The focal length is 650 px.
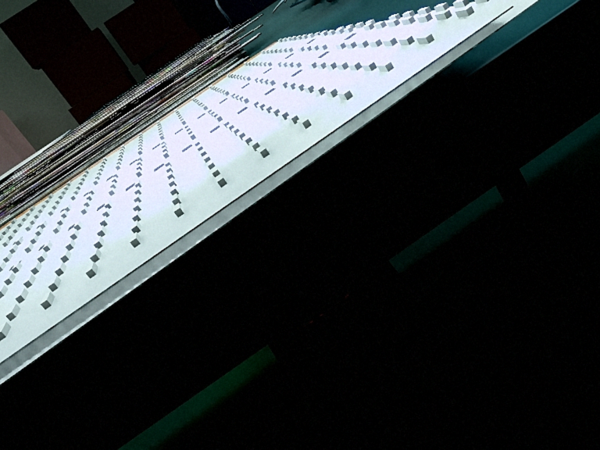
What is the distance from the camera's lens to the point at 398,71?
0.122m

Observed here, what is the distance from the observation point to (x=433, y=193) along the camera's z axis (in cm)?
15.3

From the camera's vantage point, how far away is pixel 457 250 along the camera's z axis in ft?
5.323

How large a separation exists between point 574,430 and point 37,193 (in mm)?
845

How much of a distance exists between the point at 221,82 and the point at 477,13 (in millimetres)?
199

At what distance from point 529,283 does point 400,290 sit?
0.957 ft

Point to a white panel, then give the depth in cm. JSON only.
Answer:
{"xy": [14, 292], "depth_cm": 15.6}

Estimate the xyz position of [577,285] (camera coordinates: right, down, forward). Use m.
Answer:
(0.541, 0.118, 1.248)

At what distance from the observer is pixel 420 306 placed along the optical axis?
1.506 m

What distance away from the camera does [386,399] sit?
129.7 cm

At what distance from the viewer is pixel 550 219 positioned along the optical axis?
117.1cm

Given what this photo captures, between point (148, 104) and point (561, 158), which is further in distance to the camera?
point (561, 158)

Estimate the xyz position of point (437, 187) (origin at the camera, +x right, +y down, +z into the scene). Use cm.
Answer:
(3.3, -0.9, 15.3)

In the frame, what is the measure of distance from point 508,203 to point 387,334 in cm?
44.0

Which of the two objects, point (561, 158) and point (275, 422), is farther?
point (561, 158)

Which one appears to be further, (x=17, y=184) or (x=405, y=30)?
(x=17, y=184)

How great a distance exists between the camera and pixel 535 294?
1299 mm

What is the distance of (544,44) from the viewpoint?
0.489 feet
